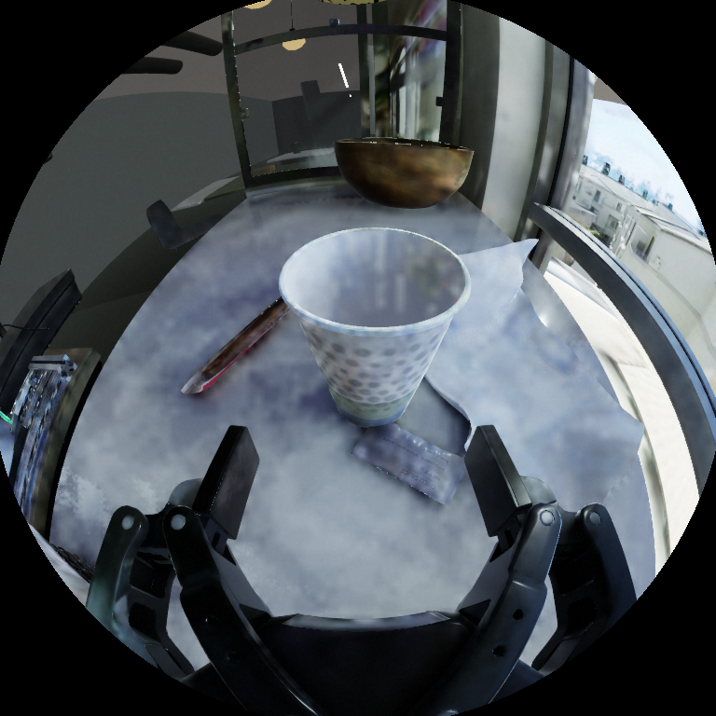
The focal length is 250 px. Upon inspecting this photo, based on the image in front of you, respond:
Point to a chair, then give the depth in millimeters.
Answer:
(166,245), 1317 millimeters

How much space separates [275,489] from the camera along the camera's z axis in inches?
6.05

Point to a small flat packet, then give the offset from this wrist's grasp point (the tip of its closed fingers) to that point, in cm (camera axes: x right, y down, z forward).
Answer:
[397, 452], offset (2.5, 3.6, 5.9)

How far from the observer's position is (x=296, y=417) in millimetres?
189

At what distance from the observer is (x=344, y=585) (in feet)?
0.37

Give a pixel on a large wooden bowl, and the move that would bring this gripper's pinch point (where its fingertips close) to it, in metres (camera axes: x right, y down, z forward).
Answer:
[445, 166], offset (0.155, -0.371, 0.245)

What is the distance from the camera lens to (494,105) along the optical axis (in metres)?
0.30

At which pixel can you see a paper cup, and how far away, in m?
(355,286), 0.163 m

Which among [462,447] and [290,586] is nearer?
[290,586]

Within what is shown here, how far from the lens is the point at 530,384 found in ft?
0.64

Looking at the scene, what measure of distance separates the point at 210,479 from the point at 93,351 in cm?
53.7

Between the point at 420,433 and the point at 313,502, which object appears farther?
the point at 420,433

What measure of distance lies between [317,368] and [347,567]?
157 mm

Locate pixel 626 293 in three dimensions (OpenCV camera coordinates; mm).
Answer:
(414, -100, 225)

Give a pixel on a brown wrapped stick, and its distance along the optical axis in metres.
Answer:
(236, 343), 0.222 metres

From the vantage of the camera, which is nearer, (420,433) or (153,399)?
(420,433)

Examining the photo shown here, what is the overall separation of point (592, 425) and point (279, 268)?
1.336 ft

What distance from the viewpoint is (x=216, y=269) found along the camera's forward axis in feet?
1.13

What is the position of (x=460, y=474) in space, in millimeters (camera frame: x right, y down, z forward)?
(70, 79, 152)

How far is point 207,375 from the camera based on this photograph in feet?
0.67

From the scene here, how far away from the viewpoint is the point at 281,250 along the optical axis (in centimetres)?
36.4

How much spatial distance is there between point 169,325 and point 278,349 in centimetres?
17.8
